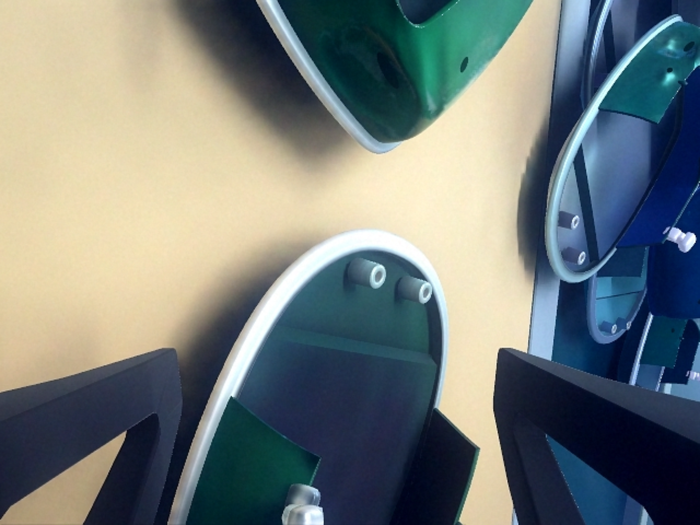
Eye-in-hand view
**Question:** Let me know the depth of point 317,266. A rough figure will do.
**Answer:** 21 centimetres

**Question:** Compute the norm of the vector from the housing near 646,154 to point 317,266. A rough figure will do.
**Answer:** 34 centimetres

**Question:** 30 centimetres — is point 302,515 closer than that to the camera?
**Answer:** Yes

**Question:** Please compute the straight-line distance between point 302,515 and point 401,229. A rough figure will do.
**Answer:** 17 centimetres

**Question:** Along the camera's viewing axis, how much farther is the housing near 646,154 than point 401,229? A rough figure will do.
**Answer:** 15 centimetres

